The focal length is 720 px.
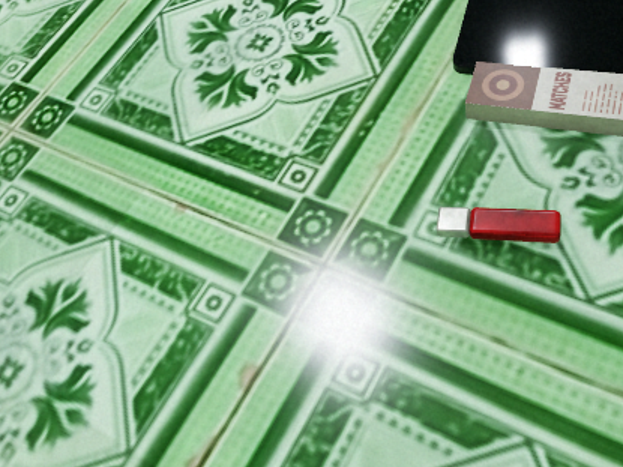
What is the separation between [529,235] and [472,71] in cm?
19.7

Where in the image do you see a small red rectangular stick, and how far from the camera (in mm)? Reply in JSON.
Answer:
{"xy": [454, 221], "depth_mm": 619}

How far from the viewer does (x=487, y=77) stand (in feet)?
2.217

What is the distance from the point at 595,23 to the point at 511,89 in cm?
12.0

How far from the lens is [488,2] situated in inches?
29.12

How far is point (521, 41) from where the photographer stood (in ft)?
2.305

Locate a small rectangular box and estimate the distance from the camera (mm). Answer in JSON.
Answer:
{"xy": [545, 93], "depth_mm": 650}

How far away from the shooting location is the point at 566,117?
0.639m

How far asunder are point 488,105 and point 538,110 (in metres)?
0.045

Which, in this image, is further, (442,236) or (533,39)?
(533,39)

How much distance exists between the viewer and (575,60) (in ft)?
2.214

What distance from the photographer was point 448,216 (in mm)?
623

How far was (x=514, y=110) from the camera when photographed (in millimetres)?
653

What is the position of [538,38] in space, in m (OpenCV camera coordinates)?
(0.225, -0.193, 0.700)

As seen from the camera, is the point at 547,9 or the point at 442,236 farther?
the point at 547,9

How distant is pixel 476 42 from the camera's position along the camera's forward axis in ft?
2.347

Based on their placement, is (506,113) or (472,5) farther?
(472,5)

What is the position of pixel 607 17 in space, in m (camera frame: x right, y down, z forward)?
(0.291, -0.212, 0.692)

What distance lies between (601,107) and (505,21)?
0.495 ft
